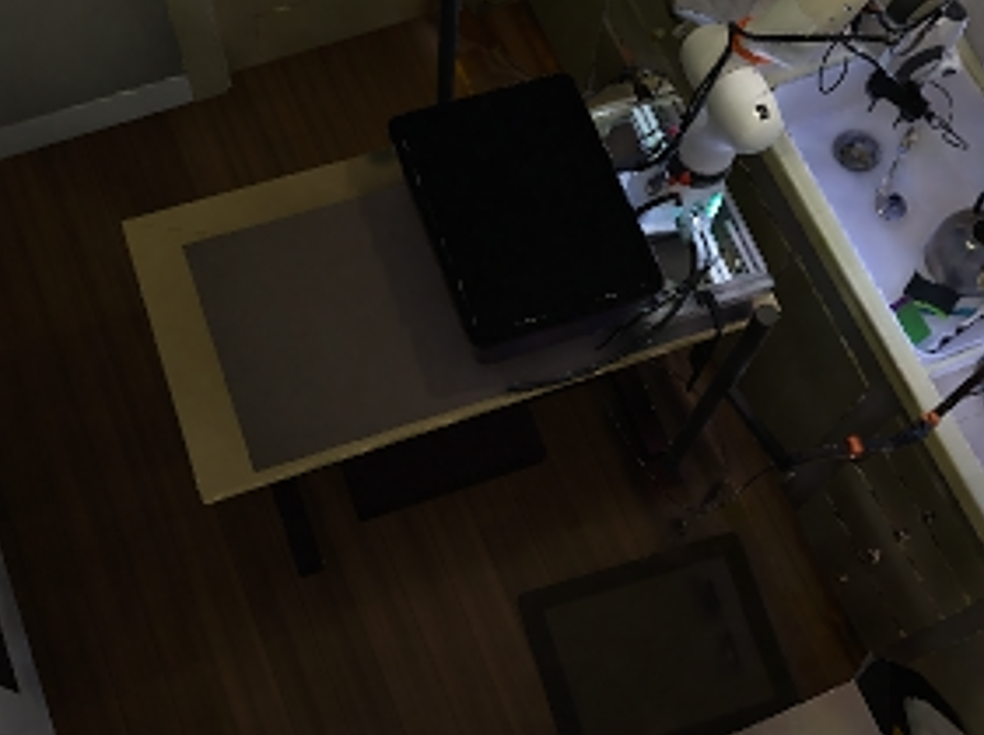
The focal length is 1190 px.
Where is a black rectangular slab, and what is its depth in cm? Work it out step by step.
Pixel: (477, 162)
Endpoints: (430, 242), (616, 170)
Size in pixels = sqrt((616 - 430)**2 + (242 - 170)**2) = 199 px
Real size ~ 39.1 cm
Depth = focal length * real size / size in pixels = 1190 * 39.1 / 199 = 233.8 cm
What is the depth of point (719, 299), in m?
2.376
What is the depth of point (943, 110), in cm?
279.2
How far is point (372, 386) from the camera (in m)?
2.289
